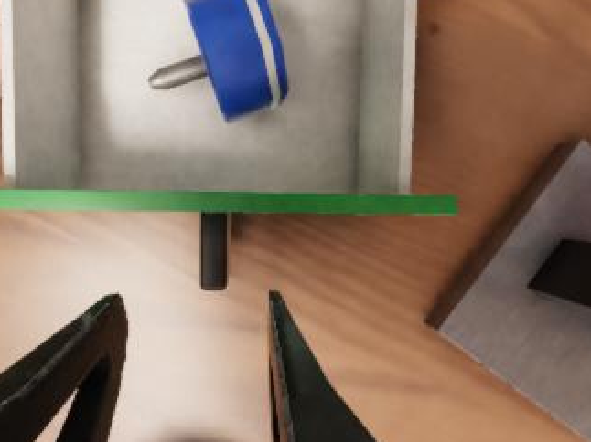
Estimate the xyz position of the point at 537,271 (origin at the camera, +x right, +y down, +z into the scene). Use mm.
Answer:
(107, 23, 179)

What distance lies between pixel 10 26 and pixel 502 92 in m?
0.206

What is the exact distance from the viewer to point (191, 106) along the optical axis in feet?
0.499

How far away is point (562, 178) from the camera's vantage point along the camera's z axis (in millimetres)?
178

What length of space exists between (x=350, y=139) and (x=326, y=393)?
0.414 ft

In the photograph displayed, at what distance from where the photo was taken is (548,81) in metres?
0.189

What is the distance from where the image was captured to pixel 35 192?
0.094 meters

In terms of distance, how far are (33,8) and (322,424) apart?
0.496ft

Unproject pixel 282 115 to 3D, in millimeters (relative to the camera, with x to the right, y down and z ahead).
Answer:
(-8, -47, 158)

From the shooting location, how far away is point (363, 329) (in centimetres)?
18.5

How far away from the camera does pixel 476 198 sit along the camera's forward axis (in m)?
0.188

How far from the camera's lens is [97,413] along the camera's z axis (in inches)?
2.92

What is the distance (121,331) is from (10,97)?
8.3 centimetres

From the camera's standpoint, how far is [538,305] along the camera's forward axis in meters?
0.181
